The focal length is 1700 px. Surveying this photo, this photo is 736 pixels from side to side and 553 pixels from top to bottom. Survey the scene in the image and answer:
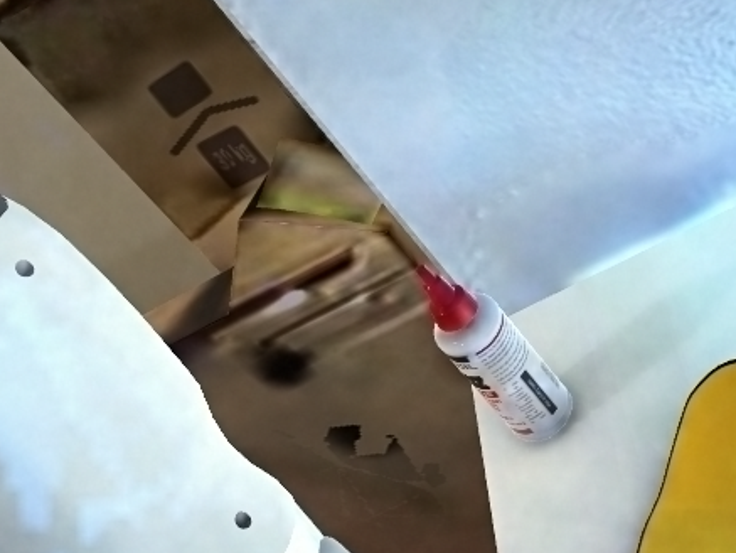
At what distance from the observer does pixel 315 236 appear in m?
1.36

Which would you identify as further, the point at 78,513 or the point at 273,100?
the point at 273,100

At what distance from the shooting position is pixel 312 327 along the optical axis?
1430mm

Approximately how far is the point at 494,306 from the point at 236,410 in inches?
22.07

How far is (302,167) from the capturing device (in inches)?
54.74

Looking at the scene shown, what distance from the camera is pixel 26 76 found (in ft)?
6.70

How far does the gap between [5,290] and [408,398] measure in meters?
1.10

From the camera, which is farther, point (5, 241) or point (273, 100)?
point (273, 100)

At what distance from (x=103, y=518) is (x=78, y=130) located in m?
1.73

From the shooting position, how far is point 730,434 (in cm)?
90.8

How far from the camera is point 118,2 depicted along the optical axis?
1.35m

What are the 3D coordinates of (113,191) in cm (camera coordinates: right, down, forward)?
(-32.6, -10.9, 217.0)

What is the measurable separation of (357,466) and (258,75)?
37.9 cm

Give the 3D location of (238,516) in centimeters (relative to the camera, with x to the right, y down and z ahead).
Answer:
(-3.4, 6.2, 44.3)

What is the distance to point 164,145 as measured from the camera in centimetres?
145.1

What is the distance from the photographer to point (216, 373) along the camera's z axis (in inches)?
57.52

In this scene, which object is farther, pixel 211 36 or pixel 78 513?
pixel 211 36

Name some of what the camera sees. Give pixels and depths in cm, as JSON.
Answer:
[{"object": "white bottle", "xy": [504, 356], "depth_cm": 97.9}]
